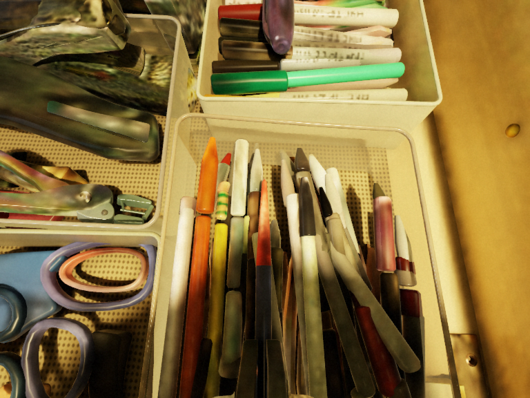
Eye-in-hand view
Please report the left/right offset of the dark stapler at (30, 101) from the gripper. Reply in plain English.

Maybe 14.9 cm to the left.

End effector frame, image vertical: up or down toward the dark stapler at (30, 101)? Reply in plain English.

Go up to aim at the dark stapler at (30, 101).

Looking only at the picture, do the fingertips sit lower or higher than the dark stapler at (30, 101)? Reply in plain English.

The fingertips are lower in the picture.

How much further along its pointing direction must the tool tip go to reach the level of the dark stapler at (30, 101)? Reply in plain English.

5.8 cm.

